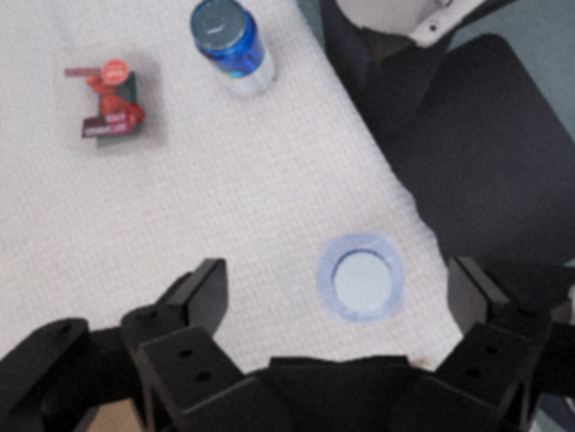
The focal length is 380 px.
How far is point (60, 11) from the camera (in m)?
0.481
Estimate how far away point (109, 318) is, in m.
0.422
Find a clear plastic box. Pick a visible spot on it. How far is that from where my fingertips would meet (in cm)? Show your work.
Where the fingertips would meet: at (338, 275), depth ≈ 15.1 cm
Clear plastic box: at (118, 72), depth ≈ 41.2 cm
Forward = object depth - fingertip depth = 41.2 - 15.1 = 26.1 cm
Right of the fingertips ≈ -24.6 cm
Down from the fingertips ≈ -16.1 cm
Distance = √(forward² + right² + down²) = √(26.1² + (-24.6)² + (-16.1)²) = 39.3 cm
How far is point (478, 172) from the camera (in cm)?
101.9
